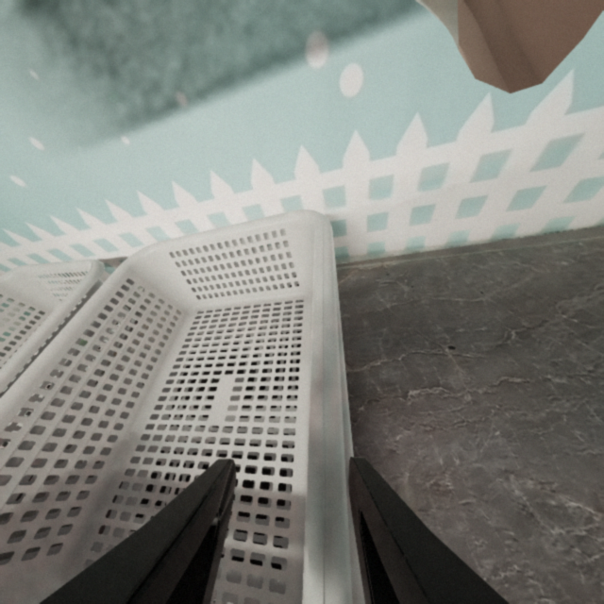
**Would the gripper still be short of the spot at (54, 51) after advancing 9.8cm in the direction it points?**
yes

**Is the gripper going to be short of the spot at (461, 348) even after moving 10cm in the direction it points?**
yes

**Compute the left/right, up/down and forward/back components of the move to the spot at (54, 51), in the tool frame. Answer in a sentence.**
The hand-frame displacement from the fingertips to the spot at (54, 51) is 22.3cm to the left, 27.7cm up and 14.7cm forward.

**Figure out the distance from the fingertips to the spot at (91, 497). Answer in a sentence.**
From the end effector fingertips to the spot at (91, 497) it is 24.6cm.

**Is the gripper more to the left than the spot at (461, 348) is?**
yes

